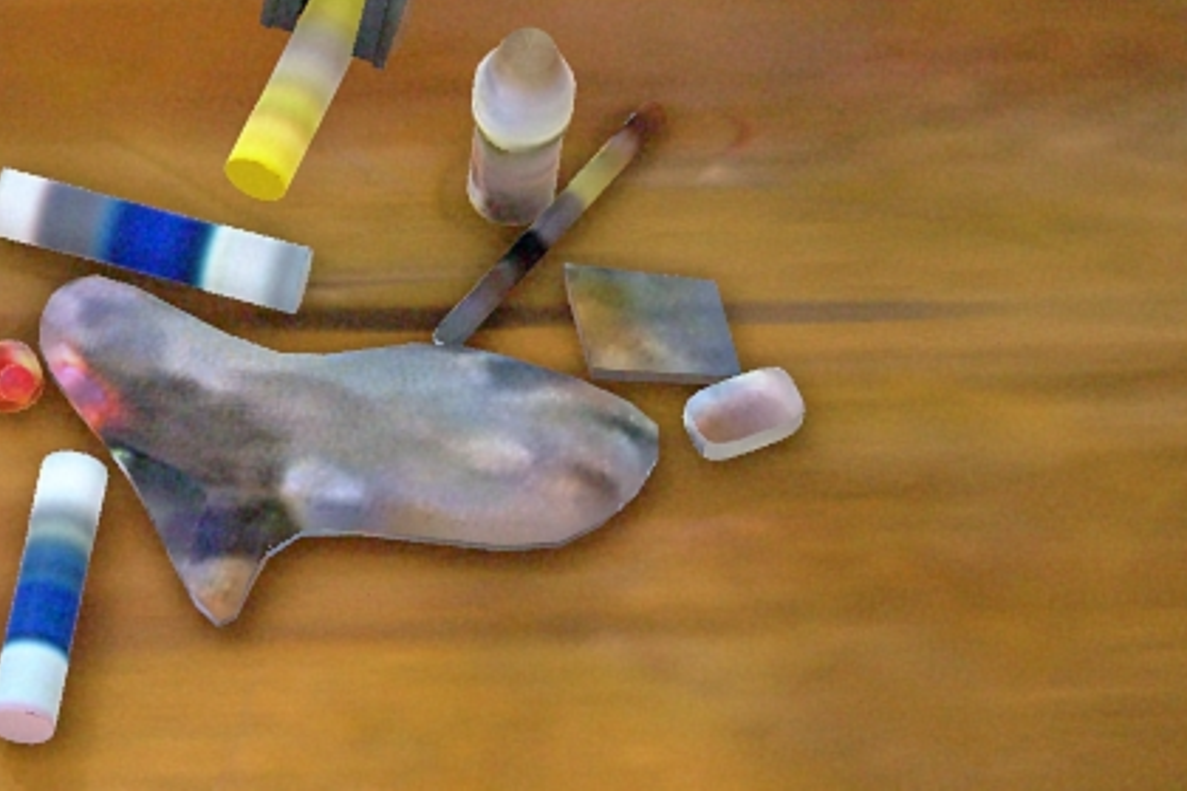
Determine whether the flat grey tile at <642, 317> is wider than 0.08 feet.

yes

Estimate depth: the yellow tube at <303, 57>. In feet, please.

7.5

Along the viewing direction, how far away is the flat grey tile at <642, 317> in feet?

7.7

